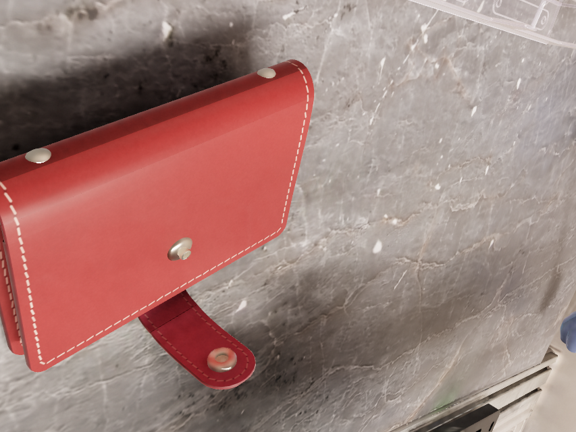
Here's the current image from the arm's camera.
| the red card holder at x=110, y=259 distance from the spot at pixel x=53, y=418 (centimeters) | 8 |
| the red card holder at x=110, y=259 distance from viewpoint (centimeters) | 19 |
| 3D dist the spot at pixel x=226, y=310 to the spot at pixel x=127, y=292 (centimeters) | 8 |
| distance from camera to the spot at pixel x=327, y=198 (centimeters) | 30 |
